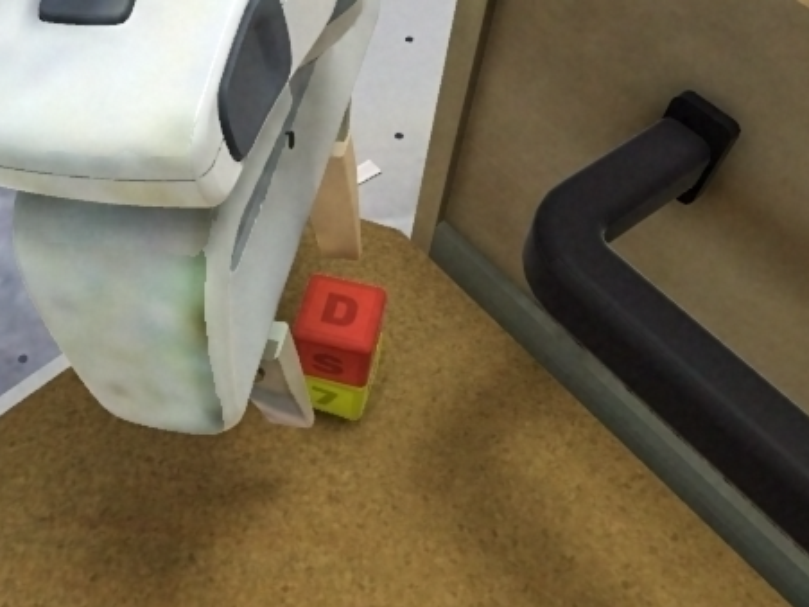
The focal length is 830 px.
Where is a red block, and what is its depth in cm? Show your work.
Position in the image: (332, 304)
Edges: (324, 380), (349, 280)
Apparent size = √((349 − 324)² + (380 − 280)²) = 103 px
Actual size ≈ 4.5 cm
Distance from the camera = focal length × actual size / apparent size = 830 × 4.5 / 103 = 36.3 cm
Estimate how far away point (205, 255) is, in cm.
17.2
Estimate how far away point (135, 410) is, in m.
0.217
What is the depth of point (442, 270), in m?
0.442
